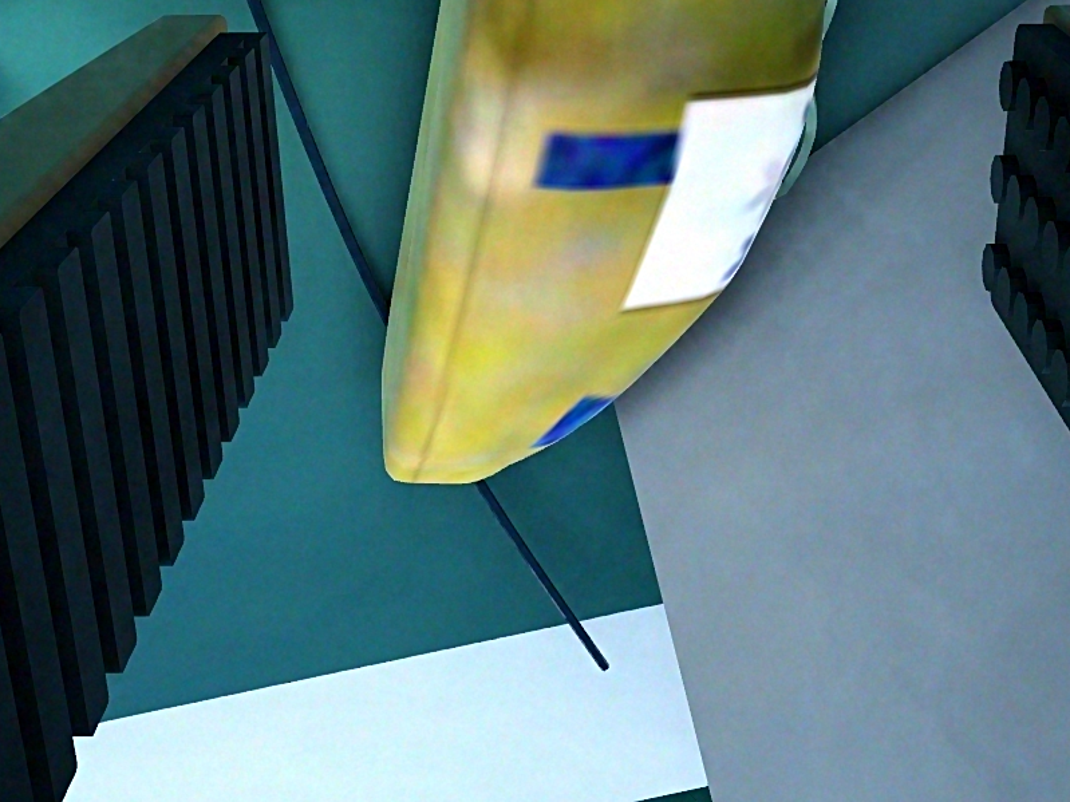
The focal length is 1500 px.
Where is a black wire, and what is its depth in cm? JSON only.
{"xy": [320, 172], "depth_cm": 16.6}
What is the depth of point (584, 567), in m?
0.215
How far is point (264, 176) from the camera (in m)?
0.093
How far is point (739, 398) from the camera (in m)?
0.162
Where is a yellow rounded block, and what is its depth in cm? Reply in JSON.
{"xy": [560, 67], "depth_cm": 12.9}
